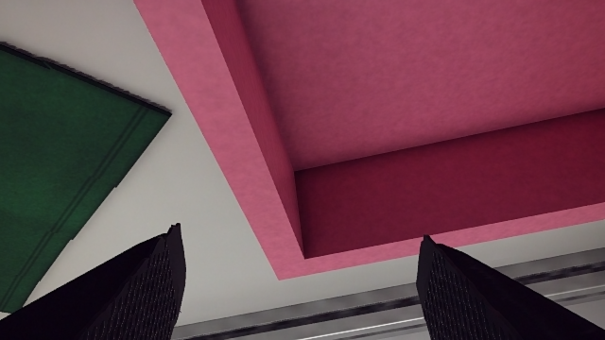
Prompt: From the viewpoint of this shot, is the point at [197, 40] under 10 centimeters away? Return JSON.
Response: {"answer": false}

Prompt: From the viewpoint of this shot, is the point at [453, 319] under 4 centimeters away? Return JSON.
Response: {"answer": false}

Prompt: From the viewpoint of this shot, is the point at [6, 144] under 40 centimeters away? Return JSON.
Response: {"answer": true}

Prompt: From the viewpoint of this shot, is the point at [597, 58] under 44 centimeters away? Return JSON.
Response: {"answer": true}

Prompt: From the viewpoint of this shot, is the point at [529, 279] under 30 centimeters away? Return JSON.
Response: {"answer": false}

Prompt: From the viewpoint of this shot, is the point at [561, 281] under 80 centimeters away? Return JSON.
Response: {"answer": true}

